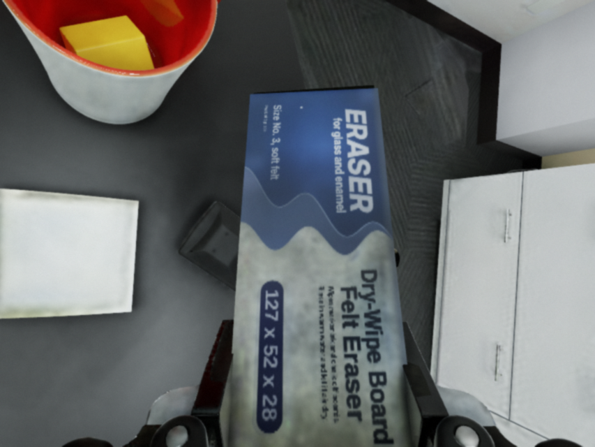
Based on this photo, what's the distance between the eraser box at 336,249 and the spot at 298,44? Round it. Approximately 1.34 m.
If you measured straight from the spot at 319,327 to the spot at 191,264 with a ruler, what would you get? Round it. Approximately 0.19 m.
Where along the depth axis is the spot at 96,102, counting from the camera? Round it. Approximately 0.20 m.
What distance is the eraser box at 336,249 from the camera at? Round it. Approximately 0.11 m.
